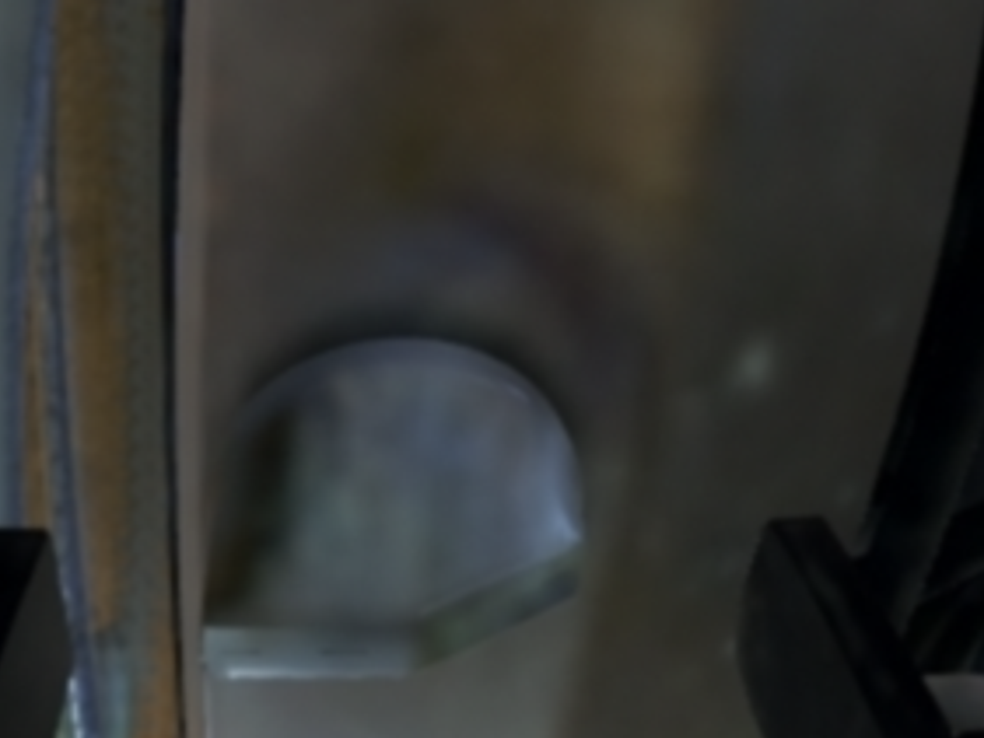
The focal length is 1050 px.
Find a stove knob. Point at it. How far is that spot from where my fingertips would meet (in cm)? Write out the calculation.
Where the fingertips would meet: at (403, 548), depth: about 12.1 cm
Stove knob: at (365, 501), depth: about 11.2 cm
Ahead = object depth - fingertip depth = 11.2 - 12.1 = -0.9 cm
Right of the fingertips: about -0.5 cm
Down from the fingertips: about -0.8 cm
Total distance = sqrt(ahead^2 + right^2 + down^2) = sqrt((-0.9)^2 + (-0.5)^2 + (-0.8)^2) = 1.3 cm
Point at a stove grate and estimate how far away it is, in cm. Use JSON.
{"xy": [961, 389], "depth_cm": 14.0}
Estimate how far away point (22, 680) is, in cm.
9.4
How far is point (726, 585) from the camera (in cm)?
14.7
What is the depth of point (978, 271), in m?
0.136
